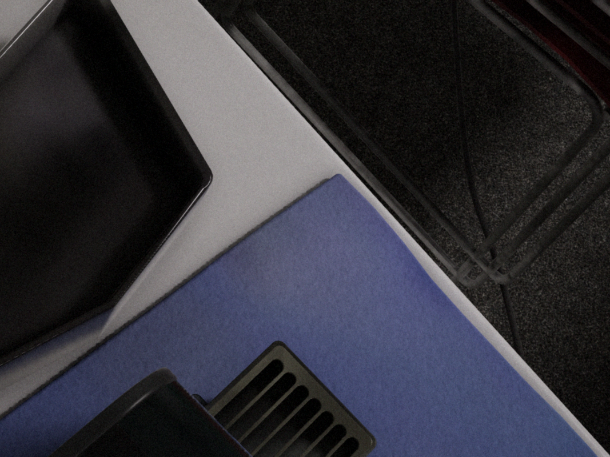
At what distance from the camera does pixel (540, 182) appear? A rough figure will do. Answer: 1.4 m
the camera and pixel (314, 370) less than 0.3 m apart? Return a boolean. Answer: false
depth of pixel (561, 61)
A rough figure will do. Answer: 1.8 m
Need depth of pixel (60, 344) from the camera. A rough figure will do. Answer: 0.5 m
